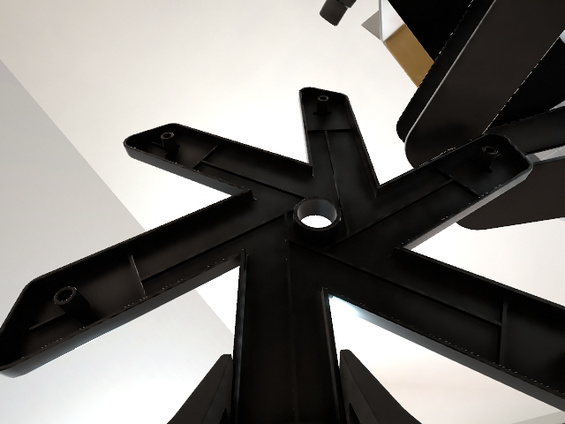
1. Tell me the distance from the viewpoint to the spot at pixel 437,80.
Approximately 16.3 in.
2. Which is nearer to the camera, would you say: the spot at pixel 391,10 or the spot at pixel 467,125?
The spot at pixel 467,125.
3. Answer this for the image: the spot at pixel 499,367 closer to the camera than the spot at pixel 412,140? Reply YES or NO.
YES.
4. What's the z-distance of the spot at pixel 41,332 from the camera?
Approximately 4.8 in.
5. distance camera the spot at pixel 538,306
Approximately 4.7 in.
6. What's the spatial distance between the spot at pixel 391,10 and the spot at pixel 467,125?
Approximately 16.6 in.
